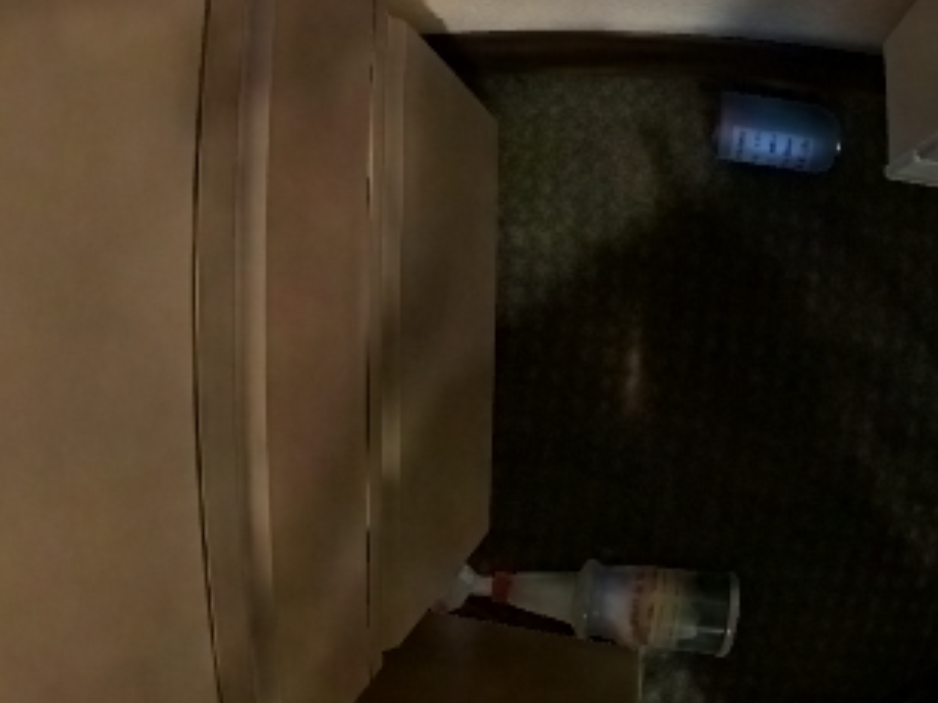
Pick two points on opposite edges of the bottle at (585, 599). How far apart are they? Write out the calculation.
Physical span ≈ 8.0 cm
Edges: (581, 638), (591, 559)
Apparent span = √((591 - 581)² + (638 - 559)²) = 80 px
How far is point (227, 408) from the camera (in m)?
0.238
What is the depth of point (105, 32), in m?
0.157
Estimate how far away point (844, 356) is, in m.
0.615
